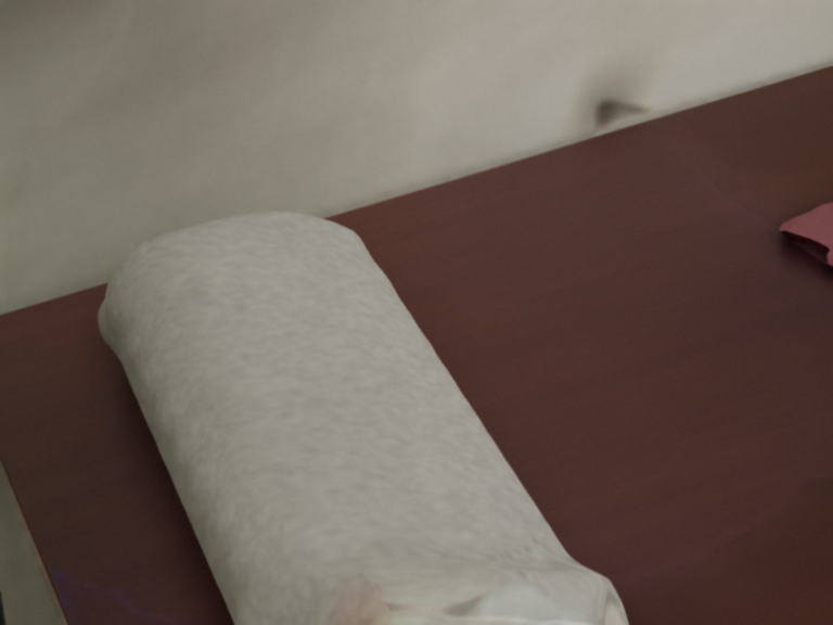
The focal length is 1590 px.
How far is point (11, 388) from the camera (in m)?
0.788
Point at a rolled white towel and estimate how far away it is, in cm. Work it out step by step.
Position in the image: (356, 474)
Edge pixels: (208, 563), (455, 382)
Size in pixels = √((455 - 208)² + (563 - 382)²) = 306 px
Real size ≈ 12.5 cm
Distance from the camera = focal length · real size / size in pixels = 1590 · 12.5 / 306 = 65.0 cm
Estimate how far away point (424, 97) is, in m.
0.913
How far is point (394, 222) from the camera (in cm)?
89.1
